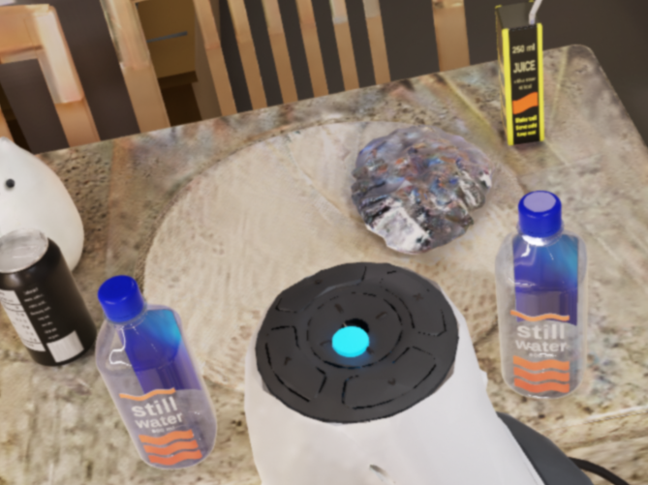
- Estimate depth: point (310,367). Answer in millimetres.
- 327 millimetres
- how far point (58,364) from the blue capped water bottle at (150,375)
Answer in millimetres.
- 216 millimetres
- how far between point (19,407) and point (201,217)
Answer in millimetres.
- 272 millimetres
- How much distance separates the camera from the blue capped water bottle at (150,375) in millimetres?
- 724 millimetres
